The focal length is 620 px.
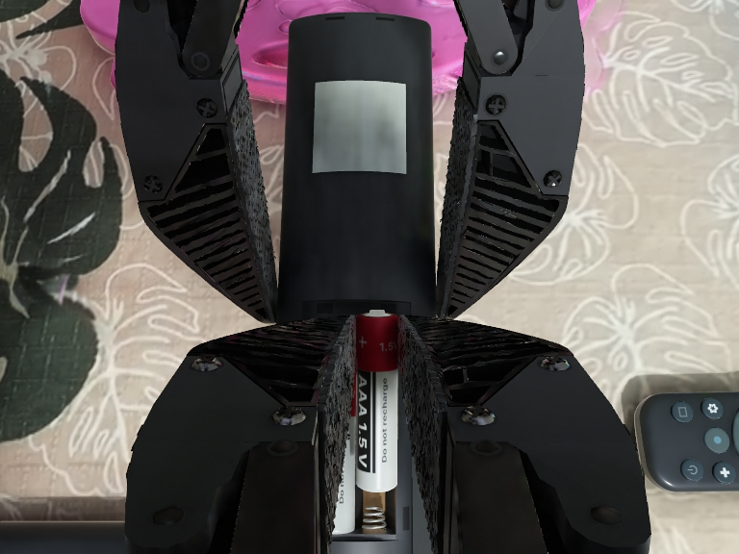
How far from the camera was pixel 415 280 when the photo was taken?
0.181 meters

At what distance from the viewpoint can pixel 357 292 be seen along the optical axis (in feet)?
0.573

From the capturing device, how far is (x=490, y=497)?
0.068 metres

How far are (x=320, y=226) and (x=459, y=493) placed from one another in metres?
0.123

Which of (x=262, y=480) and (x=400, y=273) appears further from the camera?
(x=400, y=273)

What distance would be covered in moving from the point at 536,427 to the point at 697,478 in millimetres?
192

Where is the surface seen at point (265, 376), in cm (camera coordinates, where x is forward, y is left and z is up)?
(10.5, 1.8, -1.7)

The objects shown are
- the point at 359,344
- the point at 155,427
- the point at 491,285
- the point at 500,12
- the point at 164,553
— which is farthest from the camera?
the point at 491,285

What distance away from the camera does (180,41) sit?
0.134m

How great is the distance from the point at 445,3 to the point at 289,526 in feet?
0.946

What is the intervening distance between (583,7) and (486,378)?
0.850 ft

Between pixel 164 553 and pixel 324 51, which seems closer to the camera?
pixel 164 553

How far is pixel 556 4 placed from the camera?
0.127m

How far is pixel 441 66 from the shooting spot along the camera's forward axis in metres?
0.290

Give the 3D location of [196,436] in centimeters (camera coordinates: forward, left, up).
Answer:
(8.1, 2.2, -2.1)

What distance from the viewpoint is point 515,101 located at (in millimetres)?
140

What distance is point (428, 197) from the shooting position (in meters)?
0.191
